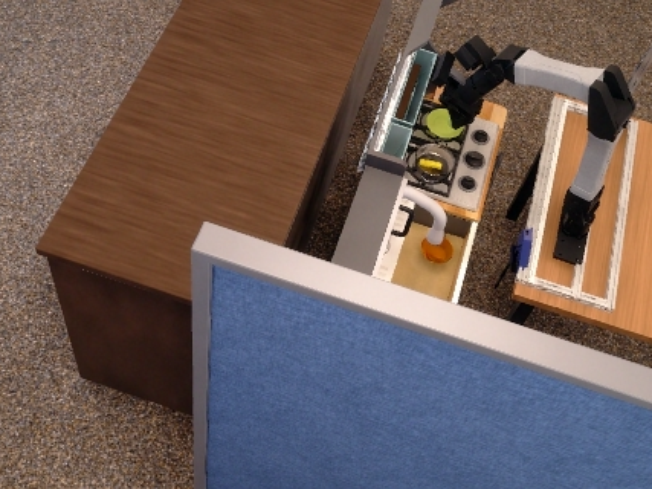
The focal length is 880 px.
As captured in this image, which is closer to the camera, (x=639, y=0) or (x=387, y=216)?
(x=387, y=216)

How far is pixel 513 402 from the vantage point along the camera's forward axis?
112.5 cm

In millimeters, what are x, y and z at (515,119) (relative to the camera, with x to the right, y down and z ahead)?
(652, -429, 3030)

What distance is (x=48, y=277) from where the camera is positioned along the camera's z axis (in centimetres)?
249.3

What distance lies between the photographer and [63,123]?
9.138 feet

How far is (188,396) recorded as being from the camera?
2222 millimetres

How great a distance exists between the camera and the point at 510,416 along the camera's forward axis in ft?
3.80

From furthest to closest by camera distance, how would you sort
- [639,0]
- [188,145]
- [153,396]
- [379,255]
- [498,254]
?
1. [639,0]
2. [498,254]
3. [153,396]
4. [188,145]
5. [379,255]

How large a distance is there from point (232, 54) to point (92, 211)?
0.55 metres

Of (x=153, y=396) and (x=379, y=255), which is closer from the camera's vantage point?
(x=379, y=255)

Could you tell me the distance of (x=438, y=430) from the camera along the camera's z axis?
1.26 meters

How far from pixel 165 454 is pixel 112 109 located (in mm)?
1164

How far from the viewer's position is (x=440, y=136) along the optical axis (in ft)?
7.21

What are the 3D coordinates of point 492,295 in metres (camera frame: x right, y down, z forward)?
(0.500, 0.154, 2.643)

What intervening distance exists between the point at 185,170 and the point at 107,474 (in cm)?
83.8

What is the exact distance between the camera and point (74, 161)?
2714mm

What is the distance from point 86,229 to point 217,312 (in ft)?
2.42

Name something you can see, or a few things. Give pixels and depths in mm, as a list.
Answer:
- tap spout (416, 197): 1836 mm
- silver metal pot (435, 148): 2166 mm
